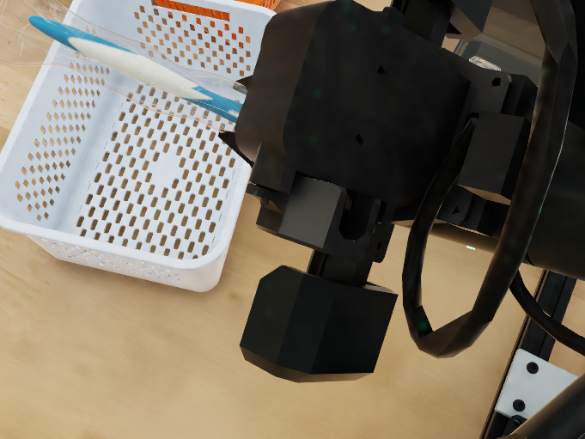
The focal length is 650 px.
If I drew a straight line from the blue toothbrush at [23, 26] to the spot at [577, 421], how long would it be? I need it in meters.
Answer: 0.284 meters.
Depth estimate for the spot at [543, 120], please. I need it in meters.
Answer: 0.119 meters.
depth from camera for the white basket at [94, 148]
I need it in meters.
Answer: 0.502 meters.
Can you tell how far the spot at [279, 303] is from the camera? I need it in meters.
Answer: 0.229 meters.
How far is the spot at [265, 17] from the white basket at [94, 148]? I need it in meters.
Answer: 0.165 meters.
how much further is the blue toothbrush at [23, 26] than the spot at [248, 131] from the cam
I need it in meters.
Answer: 0.062 meters.
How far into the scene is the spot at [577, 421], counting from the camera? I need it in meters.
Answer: 0.288 meters.
